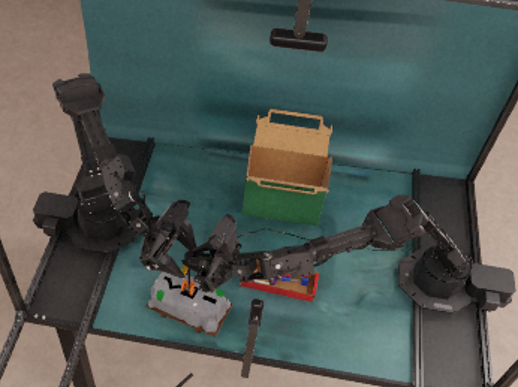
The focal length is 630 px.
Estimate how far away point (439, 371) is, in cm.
158.2
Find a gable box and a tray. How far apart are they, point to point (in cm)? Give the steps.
Gable box: at (298, 154), depth ≈ 179.9 cm
Tray: at (295, 293), depth ≈ 167.3 cm
Gap in the image plane ≈ 39.2 cm
Depth gap = 179.9 − 167.3 = 12.6 cm
Total distance = √(gap in the image plane² + depth gap²) = √(39.2² + 12.6²) = 41.2 cm
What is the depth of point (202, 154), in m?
2.002
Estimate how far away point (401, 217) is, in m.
1.385
